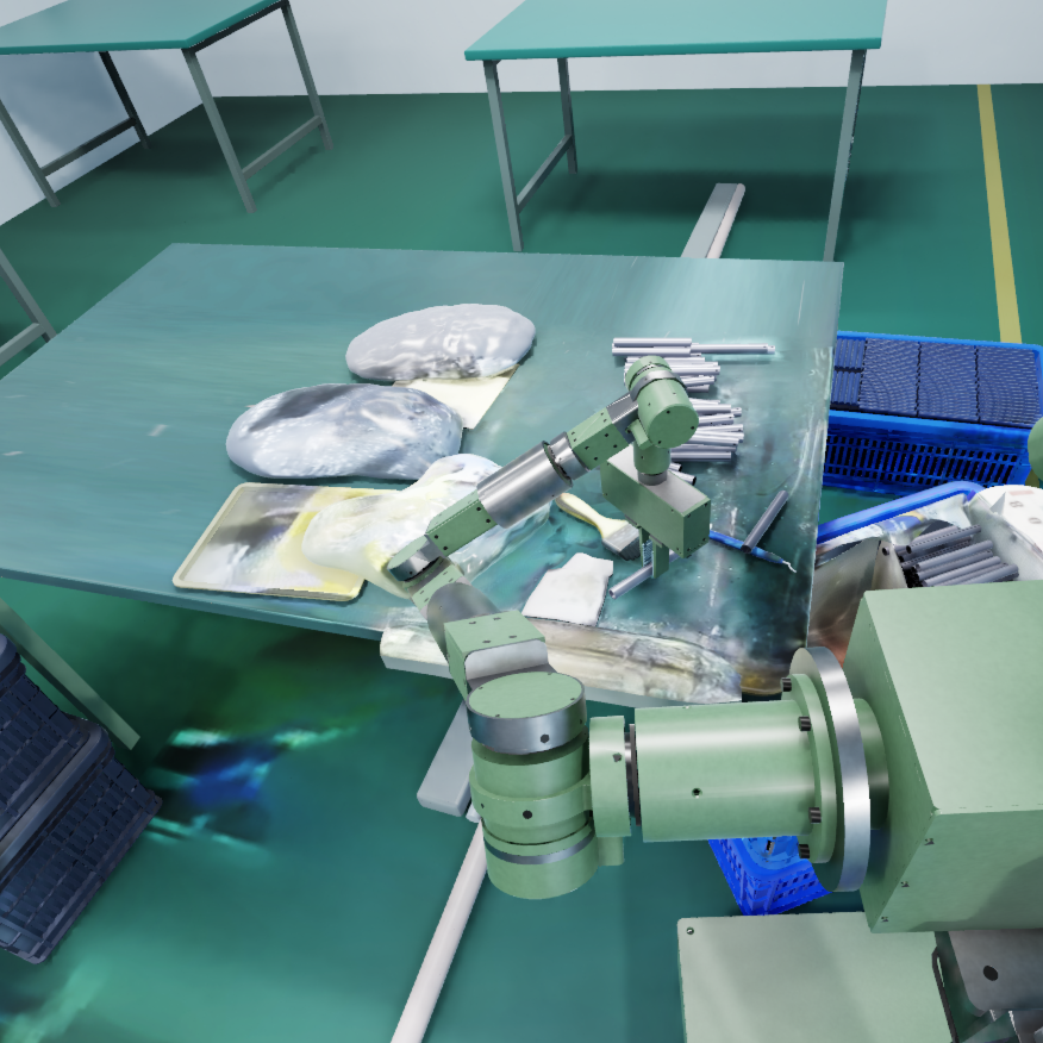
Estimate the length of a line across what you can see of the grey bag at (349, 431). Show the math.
Actual span ≈ 39.8 cm
Endpoints: (229, 430), (461, 432)
Span in the image = √((461 - 229)² + (432 - 430)²) = 232 px
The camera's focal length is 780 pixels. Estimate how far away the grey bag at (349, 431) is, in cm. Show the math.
Distance = focal length × actual span / span in the image = 780 × 39.8 / 232 = 133.8 cm
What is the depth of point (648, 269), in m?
1.66
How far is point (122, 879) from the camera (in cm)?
171.1
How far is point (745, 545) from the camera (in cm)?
107.6
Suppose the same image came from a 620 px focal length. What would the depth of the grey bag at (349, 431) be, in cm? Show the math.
Distance = focal length × actual span / span in the image = 620 × 39.8 / 232 = 106.4 cm
